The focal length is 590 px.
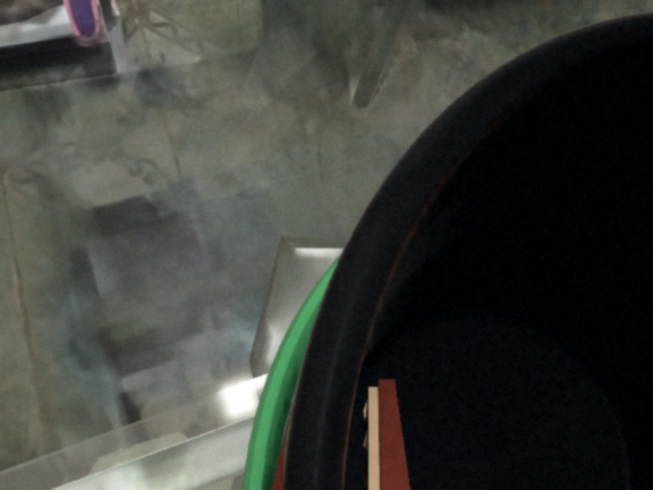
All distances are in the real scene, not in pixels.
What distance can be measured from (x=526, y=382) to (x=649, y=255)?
11.2cm

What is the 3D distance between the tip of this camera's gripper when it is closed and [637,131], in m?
0.133

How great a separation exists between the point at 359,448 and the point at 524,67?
23.2 centimetres

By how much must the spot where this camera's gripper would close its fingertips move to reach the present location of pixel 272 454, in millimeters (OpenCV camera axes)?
(-20, 23, 46)

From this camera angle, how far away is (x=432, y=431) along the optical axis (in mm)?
316

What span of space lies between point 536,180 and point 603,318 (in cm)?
14.4

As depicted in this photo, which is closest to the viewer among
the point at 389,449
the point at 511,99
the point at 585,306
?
the point at 389,449

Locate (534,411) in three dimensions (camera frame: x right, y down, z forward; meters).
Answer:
(0.118, 0.094, 0.327)

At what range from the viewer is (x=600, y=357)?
0.331 m

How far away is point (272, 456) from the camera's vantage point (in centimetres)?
17.6

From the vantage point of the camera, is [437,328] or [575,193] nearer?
[575,193]

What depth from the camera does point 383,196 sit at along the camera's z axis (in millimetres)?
117

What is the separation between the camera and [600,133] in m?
0.181

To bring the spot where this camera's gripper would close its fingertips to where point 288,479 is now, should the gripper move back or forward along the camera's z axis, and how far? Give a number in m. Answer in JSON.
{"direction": "back", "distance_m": 0.030}

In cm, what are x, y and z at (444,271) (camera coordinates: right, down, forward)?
(5.4, 1.2, 26.2)

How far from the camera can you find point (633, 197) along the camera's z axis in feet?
0.730

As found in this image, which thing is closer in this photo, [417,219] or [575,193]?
[417,219]

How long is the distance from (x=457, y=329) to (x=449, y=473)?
78mm

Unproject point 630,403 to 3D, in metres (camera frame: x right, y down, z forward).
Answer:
(0.173, 0.090, 0.324)

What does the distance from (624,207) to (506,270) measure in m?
0.075

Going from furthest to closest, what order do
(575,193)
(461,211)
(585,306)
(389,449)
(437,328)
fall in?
(437,328) > (585,306) > (575,193) > (461,211) > (389,449)

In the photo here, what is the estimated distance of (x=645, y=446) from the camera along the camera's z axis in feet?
1.042

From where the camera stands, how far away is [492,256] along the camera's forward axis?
0.271 meters

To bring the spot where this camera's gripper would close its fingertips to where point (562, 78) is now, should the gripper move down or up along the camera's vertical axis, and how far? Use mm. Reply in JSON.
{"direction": "up", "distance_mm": 79}

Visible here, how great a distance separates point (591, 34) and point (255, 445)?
14.1cm

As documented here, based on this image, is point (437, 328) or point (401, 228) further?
point (437, 328)

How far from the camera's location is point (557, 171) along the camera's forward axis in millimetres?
200
